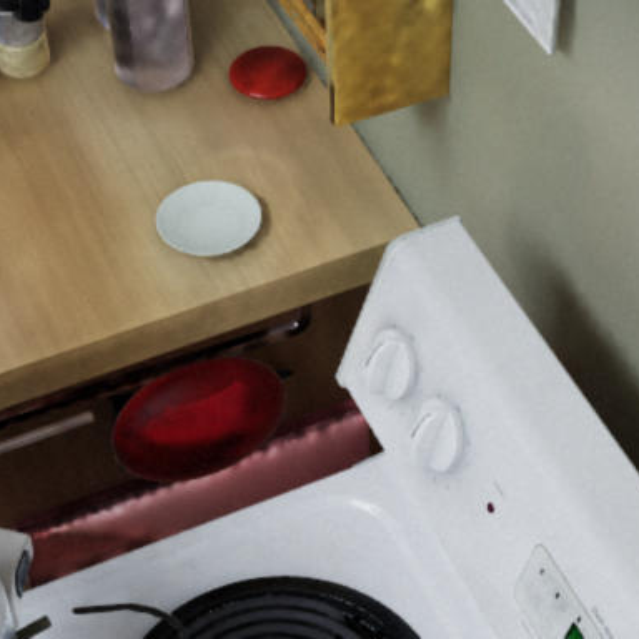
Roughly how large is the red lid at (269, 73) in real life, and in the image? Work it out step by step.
Actual size ≈ 7.6 cm
Edges: (228, 73), (307, 73)
Size in the image = 307 − 228 = 79 px
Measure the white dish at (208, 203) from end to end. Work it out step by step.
Actual size ≈ 9.3 cm
Edges: (156, 218), (261, 218)
Size in the image = 261 − 156 = 105 px
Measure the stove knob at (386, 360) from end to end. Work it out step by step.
Actual size ≈ 4.9 cm
Edges: (386, 329), (386, 397)
Size in the image = 397 − 329 = 68 px
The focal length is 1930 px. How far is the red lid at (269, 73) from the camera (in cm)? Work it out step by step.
Depth = focal length × actual size ÷ size in the image = 1930 × 7.6 ÷ 79 = 185.7 cm
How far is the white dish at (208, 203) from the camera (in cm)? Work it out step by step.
Depth = focal length × actual size ÷ size in the image = 1930 × 9.3 ÷ 105 = 170.9 cm
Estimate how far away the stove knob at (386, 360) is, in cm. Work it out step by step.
Depth = focal length × actual size ÷ size in the image = 1930 × 4.9 ÷ 68 = 139.1 cm
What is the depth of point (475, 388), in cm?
129.9
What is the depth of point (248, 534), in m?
1.503
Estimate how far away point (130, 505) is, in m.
1.907
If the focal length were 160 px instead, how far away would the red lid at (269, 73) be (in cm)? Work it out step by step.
Depth = focal length × actual size ÷ size in the image = 160 × 7.6 ÷ 79 = 15.4 cm
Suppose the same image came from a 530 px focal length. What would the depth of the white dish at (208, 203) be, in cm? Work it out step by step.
Depth = focal length × actual size ÷ size in the image = 530 × 9.3 ÷ 105 = 46.9 cm
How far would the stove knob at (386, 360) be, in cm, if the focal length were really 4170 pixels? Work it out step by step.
Depth = focal length × actual size ÷ size in the image = 4170 × 4.9 ÷ 68 = 300.5 cm
